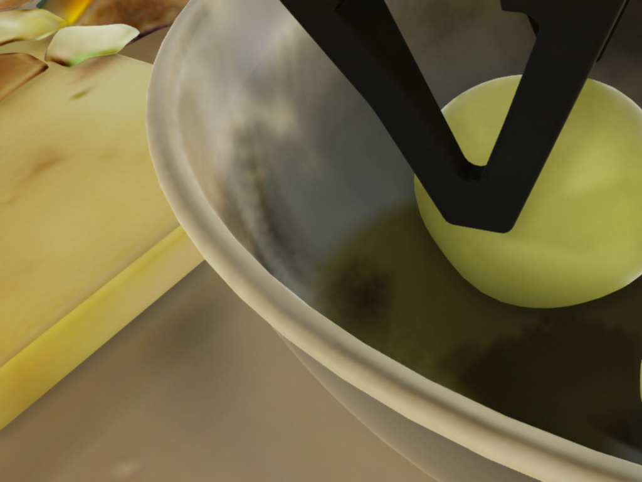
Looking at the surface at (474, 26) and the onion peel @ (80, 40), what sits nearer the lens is the surface at (474, 26).
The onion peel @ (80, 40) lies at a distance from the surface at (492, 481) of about 27.8 centimeters.
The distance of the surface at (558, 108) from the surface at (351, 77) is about 4.0 centimeters.
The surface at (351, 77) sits 18.6 centimeters from the camera.
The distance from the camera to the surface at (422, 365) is 22.1 centimeters.
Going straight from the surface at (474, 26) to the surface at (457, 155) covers 11.7 centimeters.
